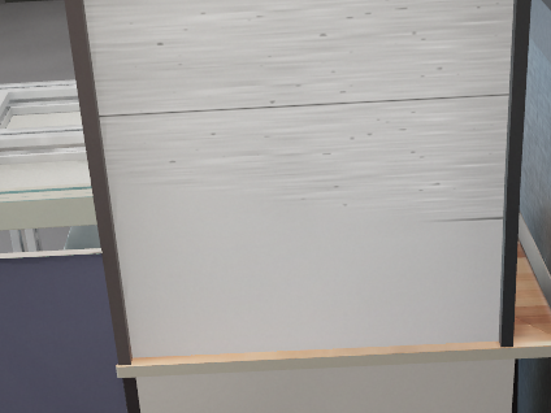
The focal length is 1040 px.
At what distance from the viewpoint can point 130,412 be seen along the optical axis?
0.94 metres

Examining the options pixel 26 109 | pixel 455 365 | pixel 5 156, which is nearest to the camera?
pixel 455 365

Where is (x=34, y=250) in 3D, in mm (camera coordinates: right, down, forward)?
(-399, 72, 1720)

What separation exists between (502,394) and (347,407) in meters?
0.14

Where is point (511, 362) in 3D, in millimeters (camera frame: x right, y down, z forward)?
(207, 138, 918)

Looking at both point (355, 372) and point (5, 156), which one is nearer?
point (355, 372)

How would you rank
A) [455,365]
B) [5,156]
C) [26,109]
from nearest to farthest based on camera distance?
1. [455,365]
2. [5,156]
3. [26,109]

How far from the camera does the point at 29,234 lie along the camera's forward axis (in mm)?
1707

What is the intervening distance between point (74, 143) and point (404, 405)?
0.68m

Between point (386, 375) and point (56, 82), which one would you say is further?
point (56, 82)

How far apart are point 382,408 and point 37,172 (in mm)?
677

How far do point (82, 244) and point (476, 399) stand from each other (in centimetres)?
74.4

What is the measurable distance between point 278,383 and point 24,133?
688mm

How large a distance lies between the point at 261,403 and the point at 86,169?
0.59 metres

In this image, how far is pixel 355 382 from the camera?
3.035ft

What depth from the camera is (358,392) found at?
0.93 meters

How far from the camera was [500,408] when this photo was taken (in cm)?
94.0

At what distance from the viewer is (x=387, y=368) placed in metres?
0.92

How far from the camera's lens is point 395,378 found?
0.92 meters

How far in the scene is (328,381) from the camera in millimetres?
924

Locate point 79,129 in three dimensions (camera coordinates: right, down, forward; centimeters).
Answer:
(-27.2, -10.8, 144.8)

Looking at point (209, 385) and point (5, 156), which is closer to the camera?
point (209, 385)

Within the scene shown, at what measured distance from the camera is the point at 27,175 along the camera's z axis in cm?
140.6
